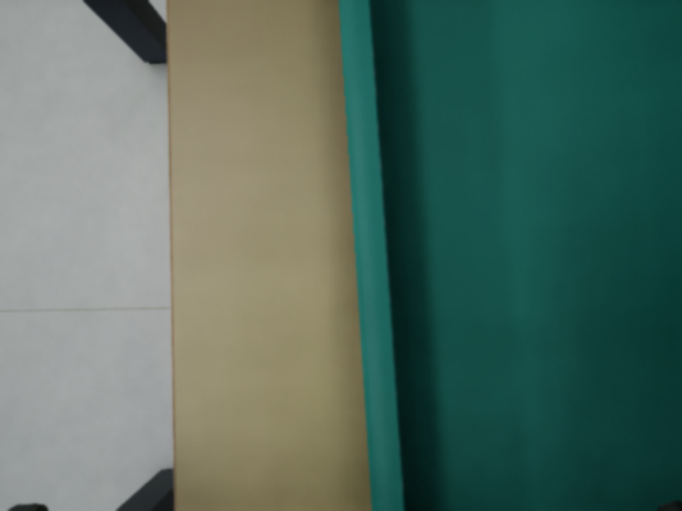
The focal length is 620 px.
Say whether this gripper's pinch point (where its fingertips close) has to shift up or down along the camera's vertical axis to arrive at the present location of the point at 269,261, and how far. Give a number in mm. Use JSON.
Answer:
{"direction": "up", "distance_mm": 42}

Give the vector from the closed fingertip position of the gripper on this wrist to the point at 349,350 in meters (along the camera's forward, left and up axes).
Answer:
(0.029, -0.001, 0.023)

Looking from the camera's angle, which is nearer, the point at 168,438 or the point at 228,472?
the point at 228,472

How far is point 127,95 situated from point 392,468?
89.9cm

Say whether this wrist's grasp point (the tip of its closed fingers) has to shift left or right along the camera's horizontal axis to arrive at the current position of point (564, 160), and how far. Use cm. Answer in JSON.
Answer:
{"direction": "right", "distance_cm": 4.3}

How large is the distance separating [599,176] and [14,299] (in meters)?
0.932

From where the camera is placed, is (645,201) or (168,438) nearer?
(645,201)

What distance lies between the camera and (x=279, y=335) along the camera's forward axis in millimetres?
127

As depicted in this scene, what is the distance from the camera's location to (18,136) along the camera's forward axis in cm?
90.0

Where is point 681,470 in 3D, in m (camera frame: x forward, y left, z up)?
(0.118, -0.064, -0.041)

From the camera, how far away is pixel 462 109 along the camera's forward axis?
4.87 inches

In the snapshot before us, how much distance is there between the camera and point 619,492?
119mm

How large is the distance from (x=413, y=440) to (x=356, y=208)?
49 millimetres

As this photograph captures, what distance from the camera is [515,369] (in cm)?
12.1

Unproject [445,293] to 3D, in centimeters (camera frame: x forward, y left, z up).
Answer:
(12.2, -2.1, -0.7)

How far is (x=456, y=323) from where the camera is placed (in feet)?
0.399

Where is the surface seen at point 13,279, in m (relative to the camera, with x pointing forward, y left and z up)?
(0.889, 0.478, -0.035)

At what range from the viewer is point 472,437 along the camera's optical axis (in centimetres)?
12.1

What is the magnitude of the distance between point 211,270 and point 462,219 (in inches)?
2.06

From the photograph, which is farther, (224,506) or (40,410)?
(40,410)

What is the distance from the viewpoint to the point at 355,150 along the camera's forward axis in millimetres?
102

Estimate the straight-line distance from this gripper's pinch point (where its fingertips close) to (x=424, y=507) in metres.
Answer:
0.028

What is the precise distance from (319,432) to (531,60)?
0.282ft

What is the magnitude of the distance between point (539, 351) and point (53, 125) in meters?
0.928

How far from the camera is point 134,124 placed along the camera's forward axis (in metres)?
0.892
